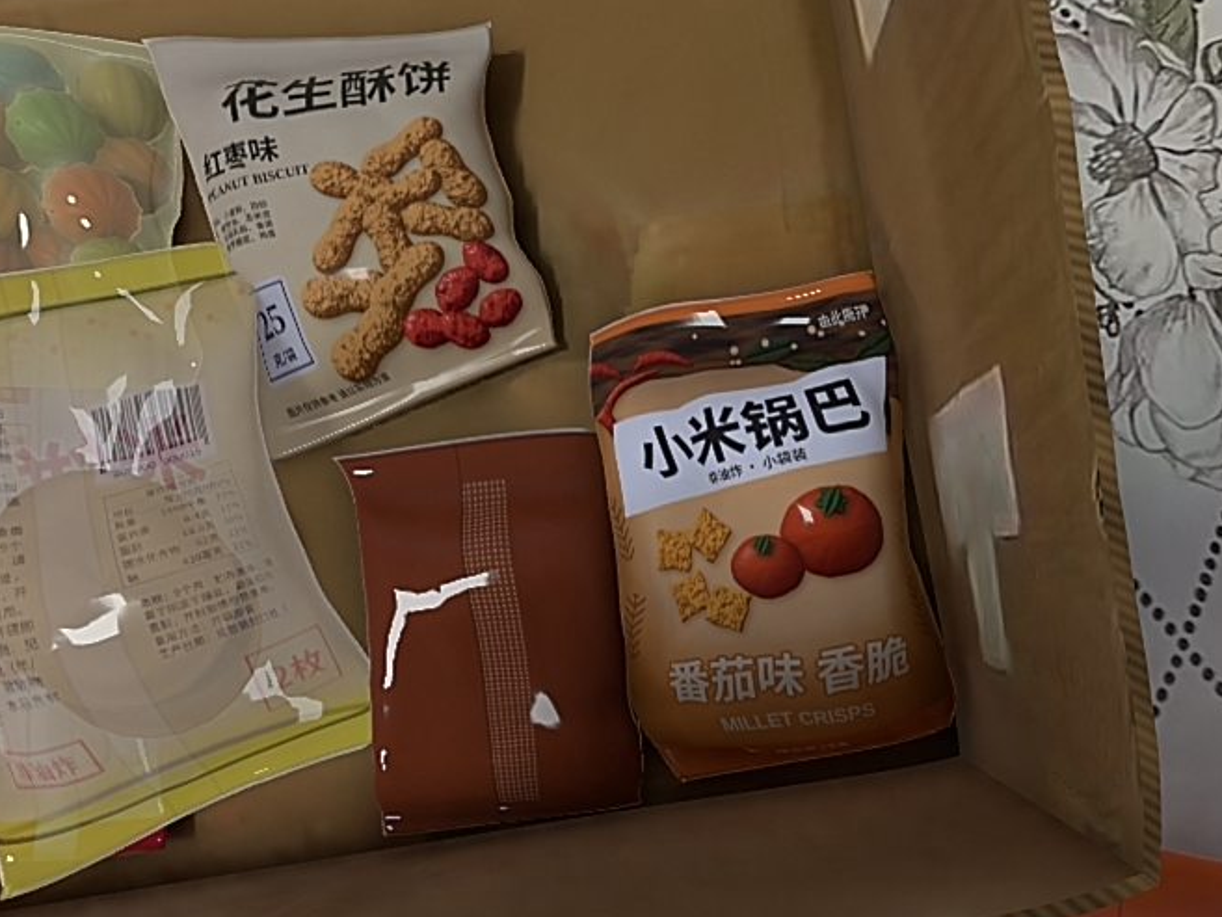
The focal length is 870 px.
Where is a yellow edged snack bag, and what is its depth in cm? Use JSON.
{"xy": [136, 655], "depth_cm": 17.5}
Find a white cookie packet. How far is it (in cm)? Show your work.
Location: (387, 311)
Endpoints: (318, 37), (428, 399)
Apparent size = √((428 - 318)² + (399 - 37)²) = 378 px
Physical size ≈ 9.0 cm
Distance from the camera = focal length · physical size / apparent size = 870 · 9.0 / 378 = 20.7 cm
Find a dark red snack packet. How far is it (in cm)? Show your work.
Location: (456, 596)
Endpoints: (467, 437), (514, 820)
Apparent size = √((514 - 467)² + (820 - 437)²) = 386 px
Physical size ≈ 9.4 cm
Distance from the camera = focal length · physical size / apparent size = 870 · 9.4 / 386 = 21.2 cm
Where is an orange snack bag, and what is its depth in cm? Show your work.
Location: (690, 425)
Endpoints: (724, 297), (804, 760)
Apparent size = √((804 - 724)² + (760 - 297)²) = 470 px
Physical size ≈ 11.3 cm
Distance from the camera = focal length · physical size / apparent size = 870 · 11.3 / 470 = 20.9 cm
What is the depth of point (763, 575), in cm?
19.2
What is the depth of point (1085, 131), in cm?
25.7
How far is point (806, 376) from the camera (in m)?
0.195
